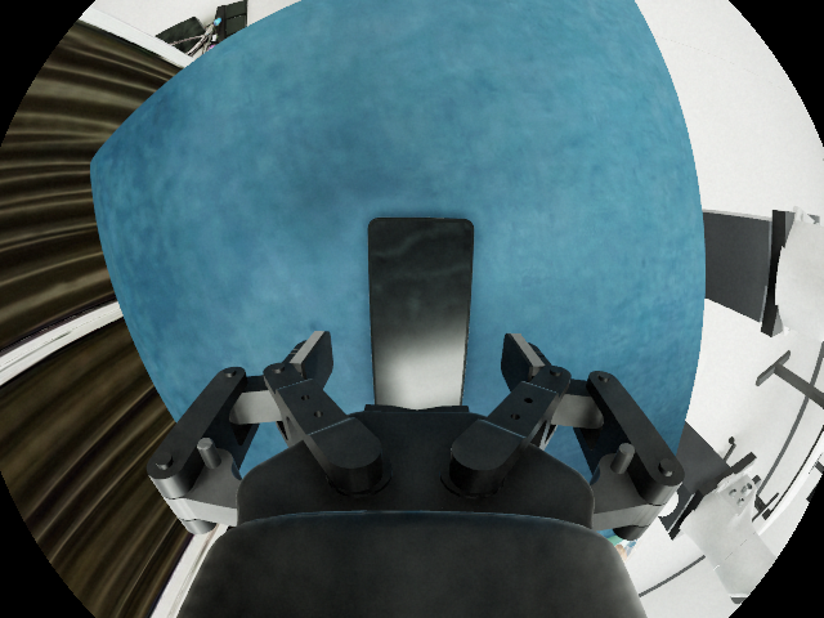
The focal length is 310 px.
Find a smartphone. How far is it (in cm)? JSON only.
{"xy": [408, 362], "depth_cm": 22.6}
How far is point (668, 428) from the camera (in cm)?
26.2
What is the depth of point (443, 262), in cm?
20.3
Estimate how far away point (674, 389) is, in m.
0.245
